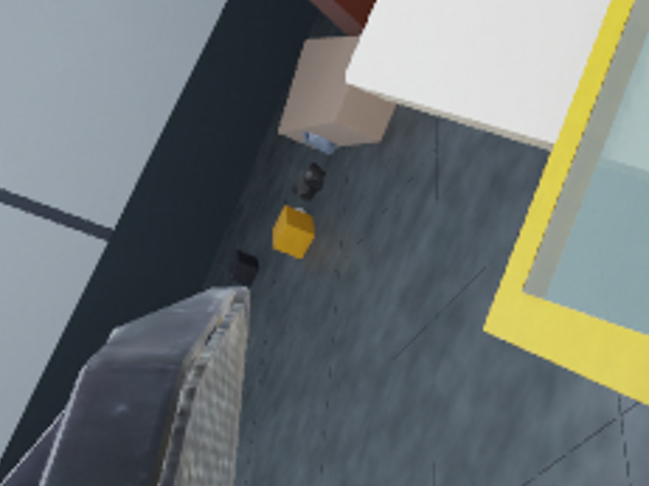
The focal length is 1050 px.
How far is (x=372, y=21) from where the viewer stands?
365 millimetres

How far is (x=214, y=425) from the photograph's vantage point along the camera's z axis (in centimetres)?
8.3

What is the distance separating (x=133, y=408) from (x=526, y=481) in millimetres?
1565

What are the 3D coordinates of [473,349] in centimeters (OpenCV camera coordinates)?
(26.7, 19.1, 187.5)

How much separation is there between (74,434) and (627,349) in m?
0.10

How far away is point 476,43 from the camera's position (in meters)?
0.27

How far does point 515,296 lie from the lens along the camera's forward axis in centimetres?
18.7

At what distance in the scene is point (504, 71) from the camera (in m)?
0.24

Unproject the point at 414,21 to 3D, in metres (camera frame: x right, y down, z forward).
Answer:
(0.027, -0.067, 0.320)

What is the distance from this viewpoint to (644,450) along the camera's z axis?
1336 mm

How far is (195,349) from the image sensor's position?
7.9 cm

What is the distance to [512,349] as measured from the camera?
1.74 meters

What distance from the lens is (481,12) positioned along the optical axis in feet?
0.88

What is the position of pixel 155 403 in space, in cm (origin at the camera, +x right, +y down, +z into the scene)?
(-1.1, 1.1, 7.1)
